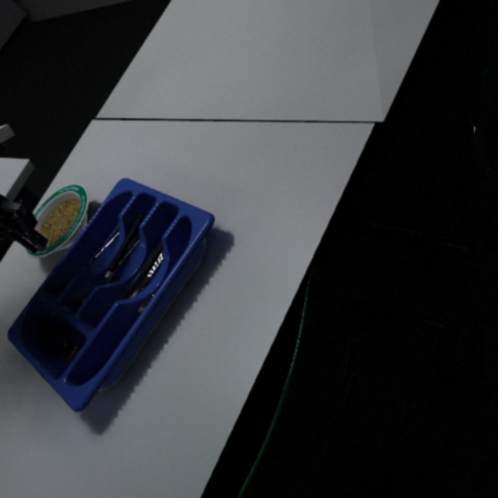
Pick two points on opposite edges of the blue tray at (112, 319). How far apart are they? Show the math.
True size ≈ 34.7 cm
Edges: (45, 379), (178, 199)
Size in the image = √((178 - 45)² + (379 - 199)²) = 224 px
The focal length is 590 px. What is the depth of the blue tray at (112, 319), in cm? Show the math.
Depth = focal length · true size / size in the image = 590 · 34.7 / 224 = 91.4 cm
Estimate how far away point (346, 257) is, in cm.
170.4
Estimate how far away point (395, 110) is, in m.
0.887
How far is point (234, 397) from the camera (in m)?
0.751
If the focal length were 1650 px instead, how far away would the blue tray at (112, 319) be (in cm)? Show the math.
Depth = focal length · true size / size in the image = 1650 · 34.7 / 224 = 255.6 cm
